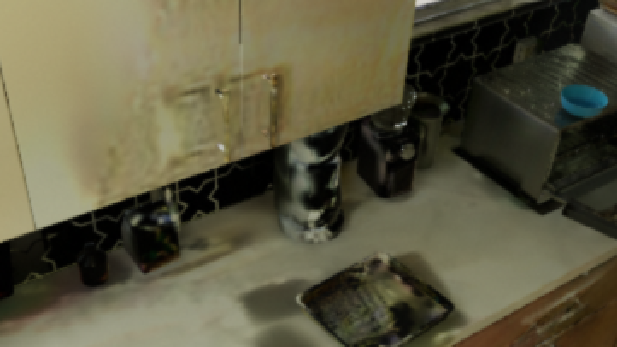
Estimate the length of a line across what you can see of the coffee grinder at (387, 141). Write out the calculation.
Real size ≈ 16.8 cm
Edges: (359, 141), (420, 141)
Size in pixels = 420 − 359 = 61 px
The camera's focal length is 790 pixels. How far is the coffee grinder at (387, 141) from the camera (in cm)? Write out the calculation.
Distance from the camera = focal length × real size ÷ size in pixels = 790 × 16.8 ÷ 61 = 217.6 cm
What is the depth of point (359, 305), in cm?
180.4
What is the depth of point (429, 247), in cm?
197.2
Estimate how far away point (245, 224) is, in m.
2.01
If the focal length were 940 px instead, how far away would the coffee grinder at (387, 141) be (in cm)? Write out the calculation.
Distance from the camera = focal length × real size ÷ size in pixels = 940 × 16.8 ÷ 61 = 258.9 cm
